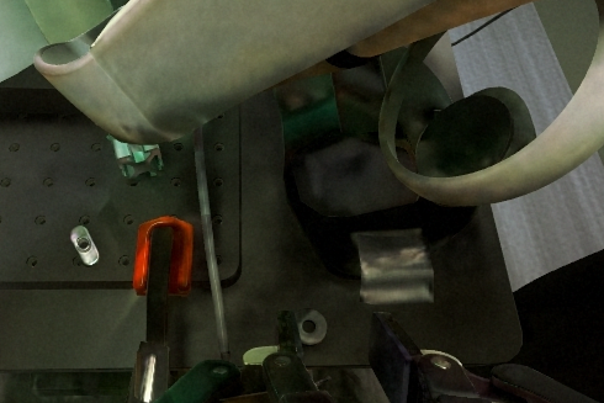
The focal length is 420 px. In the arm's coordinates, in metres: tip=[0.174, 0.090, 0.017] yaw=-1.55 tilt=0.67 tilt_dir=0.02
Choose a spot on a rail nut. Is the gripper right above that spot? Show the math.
Rail nut: at (90, 259)
Going straight down, the gripper lands at: (311, 358)
Error right in the picture ≈ -0.120 m
Error up in the picture ≈ 0.050 m
Picture right, in the arm's axes = (cos(yaw), sin(yaw)) = (cos(-1.55), sin(-1.55)) = (0.021, -1.000)
Picture up, in the arm's axes = (-sin(yaw), cos(yaw)) = (1.000, 0.021)
Move = error right × picture right + error up × picture up = -0.120 × (0.021, -1.000) + 0.050 × (1.000, 0.021) = (0.047, 0.121) m
Goal = tip + move = (0.174, 0.090) + (0.047, 0.121) = (0.221, 0.211) m
Length of the move = √(0.047² + 0.121²) = 0.130 m
Lined up (within 0.02 m)? 0.130 ≥ 0.02, so no
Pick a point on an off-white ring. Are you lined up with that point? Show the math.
Off-white ring: at (462, 137)
Going straight down, the gripper lands at: (311, 358)
Error right in the picture ≈ 0.062 m
Error up in the picture ≈ 0.085 m
Picture right, in the arm's axes = (cos(yaw), sin(yaw)) = (cos(-1.55), sin(-1.55)) = (0.021, -1.000)
Picture up, in the arm's axes = (-sin(yaw), cos(yaw)) = (1.000, 0.021)
Move = error right × picture right + error up × picture up = 0.062 × (0.021, -1.000) + 0.085 × (1.000, 0.021) = (0.086, -0.060) m
Goal = tip + move = (0.174, 0.090) + (0.086, -0.060) = (0.260, 0.030) m
Length of the move = √(0.086² + (-0.060)²) = 0.105 m
Lined up (within 0.02 m)? 0.105 ≥ 0.02, so no
